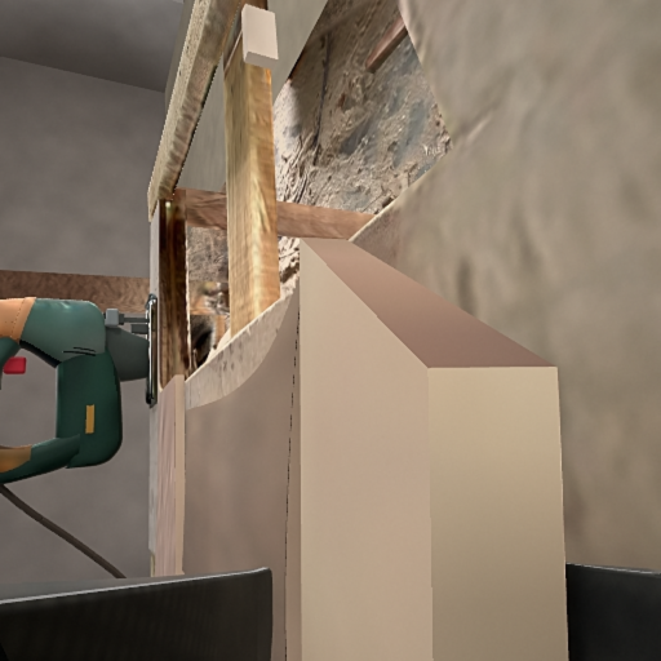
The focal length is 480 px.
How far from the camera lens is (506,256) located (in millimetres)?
108

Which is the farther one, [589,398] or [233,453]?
[233,453]

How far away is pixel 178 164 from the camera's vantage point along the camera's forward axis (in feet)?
1.988

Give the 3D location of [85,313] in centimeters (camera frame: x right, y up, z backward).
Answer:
(-30.3, 2.2, -59.5)

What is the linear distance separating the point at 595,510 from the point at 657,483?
0.013 m

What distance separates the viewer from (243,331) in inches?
11.30

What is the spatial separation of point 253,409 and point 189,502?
6.83 inches

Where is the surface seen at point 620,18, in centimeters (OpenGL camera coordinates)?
(5.2, 5.6, -8.7)

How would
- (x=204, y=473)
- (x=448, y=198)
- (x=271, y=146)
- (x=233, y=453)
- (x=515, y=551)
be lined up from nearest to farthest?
(x=515, y=551) < (x=448, y=198) < (x=233, y=453) < (x=204, y=473) < (x=271, y=146)

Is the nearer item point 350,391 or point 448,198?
point 350,391

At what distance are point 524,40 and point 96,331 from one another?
0.594 metres

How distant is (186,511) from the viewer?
37.2cm

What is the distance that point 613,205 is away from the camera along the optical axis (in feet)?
0.284

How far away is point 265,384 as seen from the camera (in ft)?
0.727

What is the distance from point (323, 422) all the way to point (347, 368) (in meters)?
0.031

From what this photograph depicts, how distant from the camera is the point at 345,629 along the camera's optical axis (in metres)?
0.095

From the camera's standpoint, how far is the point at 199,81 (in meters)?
0.472
